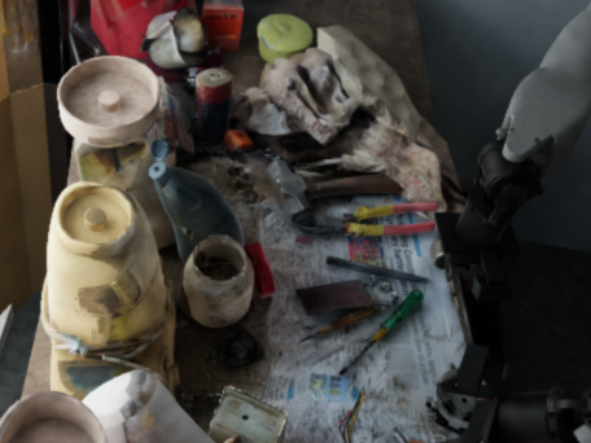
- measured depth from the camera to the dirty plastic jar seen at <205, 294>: 4 feet
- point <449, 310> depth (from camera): 4 feet
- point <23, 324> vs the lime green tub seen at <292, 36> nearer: the lime green tub seen at <292, 36>
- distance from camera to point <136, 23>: 5 feet
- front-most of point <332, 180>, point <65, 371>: point <65, 371>
